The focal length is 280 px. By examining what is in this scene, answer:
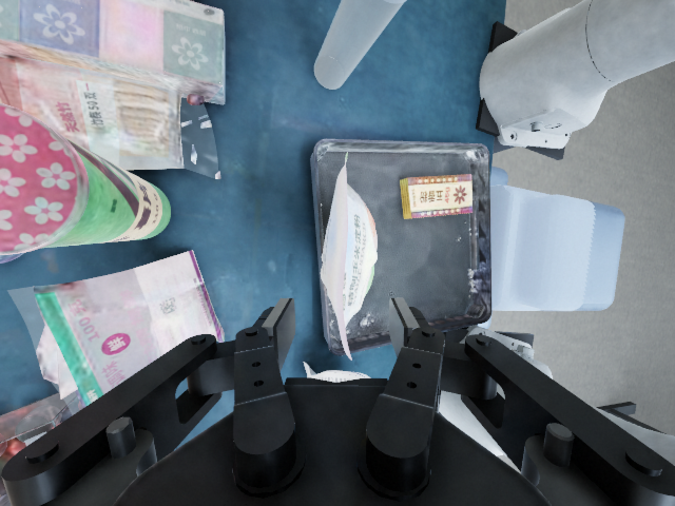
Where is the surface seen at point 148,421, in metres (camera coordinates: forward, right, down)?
(0.079, -0.053, 0.047)

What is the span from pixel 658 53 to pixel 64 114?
0.601 meters

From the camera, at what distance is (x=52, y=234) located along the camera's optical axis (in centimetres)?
13.6

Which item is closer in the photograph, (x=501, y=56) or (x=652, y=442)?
(x=652, y=442)

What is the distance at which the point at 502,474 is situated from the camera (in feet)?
0.182

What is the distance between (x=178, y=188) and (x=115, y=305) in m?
0.149

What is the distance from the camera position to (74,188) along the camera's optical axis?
137mm

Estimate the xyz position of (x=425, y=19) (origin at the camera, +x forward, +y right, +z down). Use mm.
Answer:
(419, 130, -345)

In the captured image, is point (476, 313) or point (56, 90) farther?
point (476, 313)

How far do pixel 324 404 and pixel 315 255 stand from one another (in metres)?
0.318

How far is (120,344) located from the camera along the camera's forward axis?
0.238 metres

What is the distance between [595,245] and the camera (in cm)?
53.6

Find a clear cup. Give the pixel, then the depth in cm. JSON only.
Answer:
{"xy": [355, 20], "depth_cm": 25.7}

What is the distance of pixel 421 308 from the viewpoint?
446 mm

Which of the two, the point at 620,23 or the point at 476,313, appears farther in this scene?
the point at 476,313

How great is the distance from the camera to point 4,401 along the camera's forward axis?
0.956 ft

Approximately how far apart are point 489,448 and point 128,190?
52.6 centimetres

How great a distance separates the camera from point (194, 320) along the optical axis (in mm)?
311
